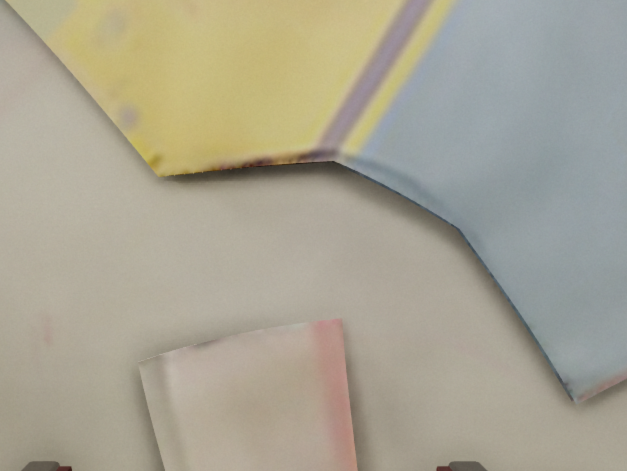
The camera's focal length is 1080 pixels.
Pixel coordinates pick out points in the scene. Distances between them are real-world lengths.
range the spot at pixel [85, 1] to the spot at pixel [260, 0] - 0.032 m
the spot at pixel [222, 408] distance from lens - 0.195 m
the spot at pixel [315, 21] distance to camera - 0.196 m
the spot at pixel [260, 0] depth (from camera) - 0.195 m
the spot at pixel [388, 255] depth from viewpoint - 0.203 m
